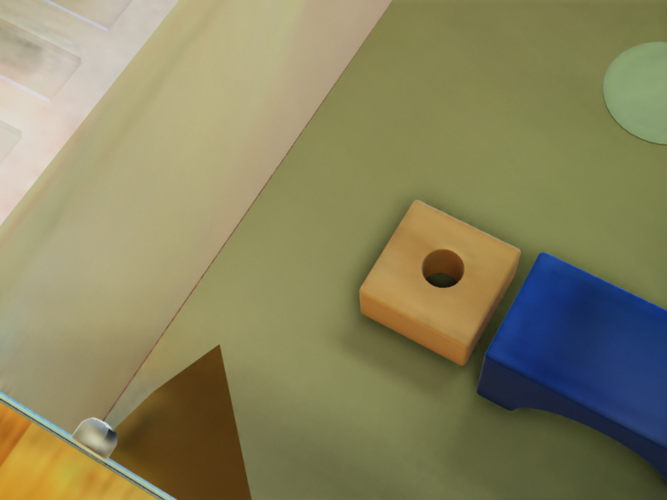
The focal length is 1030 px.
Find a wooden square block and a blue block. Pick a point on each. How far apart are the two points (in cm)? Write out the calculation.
Wooden square block: at (449, 323), depth: about 24.7 cm
Blue block: at (585, 331), depth: about 22.9 cm
Gap in the image plane: about 2.8 cm
Depth gap = 24.7 - 22.9 = 1.8 cm
Distance = sqrt(gap in the image plane^2 + depth gap^2) = sqrt(2.8^2 + 1.8^2) = 3.3 cm
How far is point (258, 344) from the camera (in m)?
0.264
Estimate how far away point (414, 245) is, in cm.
25.6
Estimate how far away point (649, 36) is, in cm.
29.7
